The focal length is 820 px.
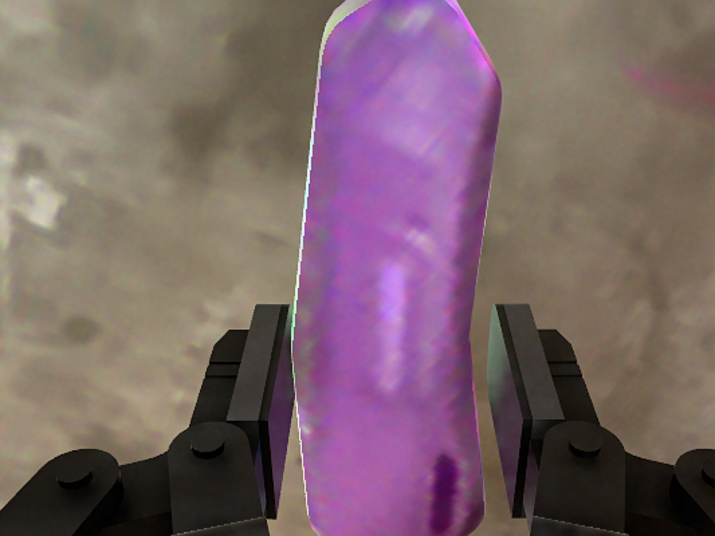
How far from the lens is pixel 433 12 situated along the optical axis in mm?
126

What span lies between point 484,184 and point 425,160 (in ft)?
0.038

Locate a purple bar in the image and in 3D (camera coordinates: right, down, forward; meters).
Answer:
(374, 366), at (0.003, 0.019, 0.160)

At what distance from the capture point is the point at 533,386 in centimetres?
13.6

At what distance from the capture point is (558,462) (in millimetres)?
119

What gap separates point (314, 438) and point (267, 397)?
0.125 ft

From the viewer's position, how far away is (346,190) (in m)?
0.141

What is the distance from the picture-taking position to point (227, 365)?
0.490 ft

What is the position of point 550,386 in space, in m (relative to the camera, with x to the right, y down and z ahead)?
(0.032, 0.020, 0.136)

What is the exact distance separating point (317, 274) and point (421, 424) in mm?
41

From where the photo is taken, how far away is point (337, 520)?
0.181m

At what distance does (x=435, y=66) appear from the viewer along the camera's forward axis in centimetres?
13.0

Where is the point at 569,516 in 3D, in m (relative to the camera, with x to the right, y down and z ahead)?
(0.029, 0.034, 0.110)

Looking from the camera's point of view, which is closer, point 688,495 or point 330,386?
point 688,495

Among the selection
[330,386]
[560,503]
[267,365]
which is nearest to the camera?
[560,503]

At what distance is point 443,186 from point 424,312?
2.6cm

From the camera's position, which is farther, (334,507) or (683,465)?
(334,507)

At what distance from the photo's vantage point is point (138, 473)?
4.96 inches
